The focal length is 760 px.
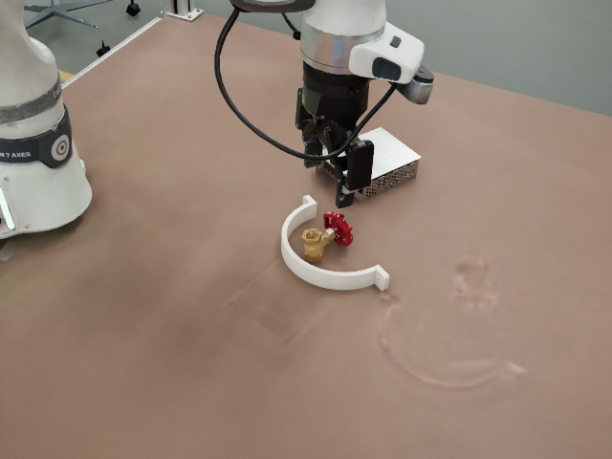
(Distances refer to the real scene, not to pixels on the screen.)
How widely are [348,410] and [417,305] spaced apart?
0.629 feet

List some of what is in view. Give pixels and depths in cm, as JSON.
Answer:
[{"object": "valve", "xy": [310, 236], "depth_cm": 103.6}, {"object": "white curved bracket", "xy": [310, 274], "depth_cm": 100.4}]

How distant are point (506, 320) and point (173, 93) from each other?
71.2 centimetres

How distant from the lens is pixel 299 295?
99.6 centimetres

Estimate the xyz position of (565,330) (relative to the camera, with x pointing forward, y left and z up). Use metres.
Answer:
(0.972, -0.330, -0.128)

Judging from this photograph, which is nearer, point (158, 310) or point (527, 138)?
point (158, 310)

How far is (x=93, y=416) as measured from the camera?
84.6 cm

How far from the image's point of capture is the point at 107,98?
132.7 cm

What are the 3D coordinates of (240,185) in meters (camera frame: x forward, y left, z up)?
(1.164, 0.100, 0.068)

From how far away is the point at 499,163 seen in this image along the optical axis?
48.60 inches

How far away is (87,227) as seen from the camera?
1078 mm

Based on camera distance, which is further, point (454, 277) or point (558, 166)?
point (558, 166)

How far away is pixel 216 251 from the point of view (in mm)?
1053

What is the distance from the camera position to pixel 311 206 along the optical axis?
43.10 inches

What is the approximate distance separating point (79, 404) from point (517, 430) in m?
0.49

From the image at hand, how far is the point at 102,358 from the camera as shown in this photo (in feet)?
2.98

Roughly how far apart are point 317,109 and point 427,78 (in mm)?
124

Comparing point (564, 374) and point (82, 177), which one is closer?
point (564, 374)
